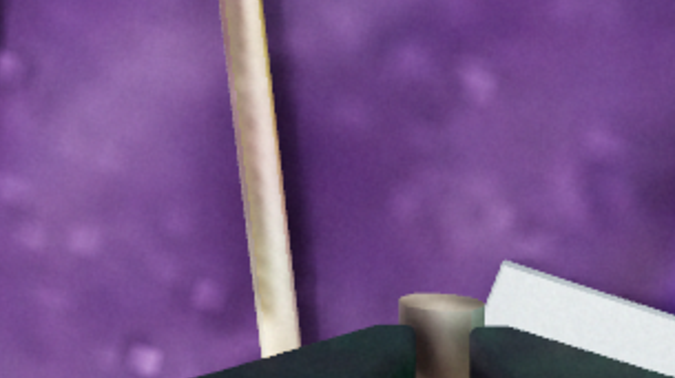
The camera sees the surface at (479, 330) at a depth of 78 mm.
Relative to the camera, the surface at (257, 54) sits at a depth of 127 mm.
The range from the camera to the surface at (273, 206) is 131 mm.
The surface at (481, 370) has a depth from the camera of 62 mm.
